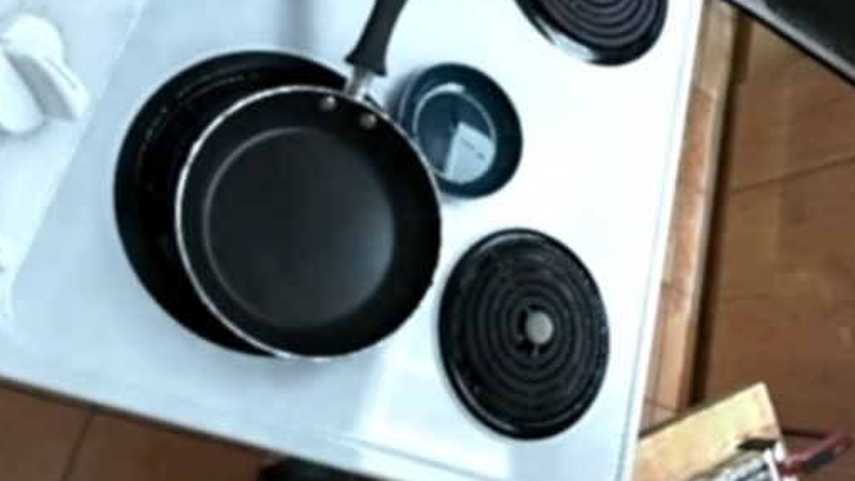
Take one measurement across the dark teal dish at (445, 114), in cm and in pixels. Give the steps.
True span: about 12.8 cm
Edges: (428, 67), (501, 190)
Span in the image = sqrt((501 - 428)^2 + (190 - 67)^2) = 143 px
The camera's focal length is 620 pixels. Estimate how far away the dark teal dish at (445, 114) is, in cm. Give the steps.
Depth = focal length * true span / span in the image = 620 * 12.8 / 143 = 55.5 cm
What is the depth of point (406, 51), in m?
0.569
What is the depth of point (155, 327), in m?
0.442
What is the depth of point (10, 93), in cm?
25.0
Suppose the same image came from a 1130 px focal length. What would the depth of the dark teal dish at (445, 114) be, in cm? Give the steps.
Depth = focal length * true span / span in the image = 1130 * 12.8 / 143 = 101.1 cm
